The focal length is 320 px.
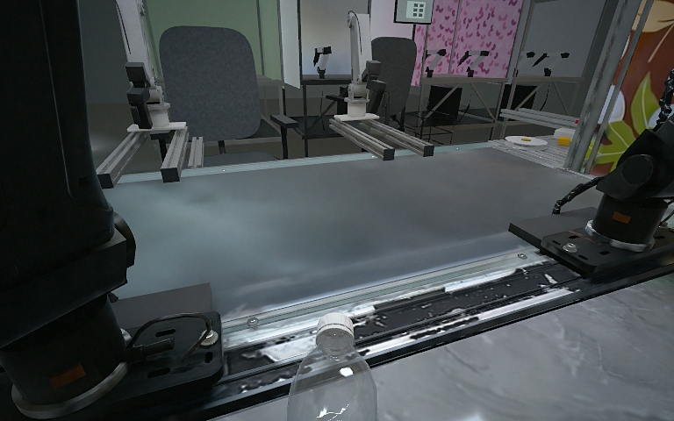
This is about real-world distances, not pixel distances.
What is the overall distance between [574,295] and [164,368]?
42.0 cm

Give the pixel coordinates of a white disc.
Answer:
(540, 143)

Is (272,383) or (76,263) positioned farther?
(272,383)

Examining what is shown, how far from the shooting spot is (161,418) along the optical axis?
0.234m

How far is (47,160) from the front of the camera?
0.401ft

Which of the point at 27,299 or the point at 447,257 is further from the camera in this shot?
the point at 447,257

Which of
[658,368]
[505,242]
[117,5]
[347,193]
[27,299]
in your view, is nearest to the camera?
[27,299]

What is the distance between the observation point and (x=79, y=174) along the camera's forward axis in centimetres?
13.8

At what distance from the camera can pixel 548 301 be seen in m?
0.354

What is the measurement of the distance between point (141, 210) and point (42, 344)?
38.2cm

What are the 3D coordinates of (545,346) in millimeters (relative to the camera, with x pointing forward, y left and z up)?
(300, -195, -127)

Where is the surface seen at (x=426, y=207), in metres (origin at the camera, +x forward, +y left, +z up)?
(0.560, -0.156, 0.005)

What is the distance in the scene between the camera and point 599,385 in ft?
0.868

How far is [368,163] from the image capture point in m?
0.776

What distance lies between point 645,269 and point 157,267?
61.3 cm

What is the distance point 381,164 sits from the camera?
771 millimetres

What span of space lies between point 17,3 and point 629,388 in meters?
0.422

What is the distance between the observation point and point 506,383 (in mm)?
265
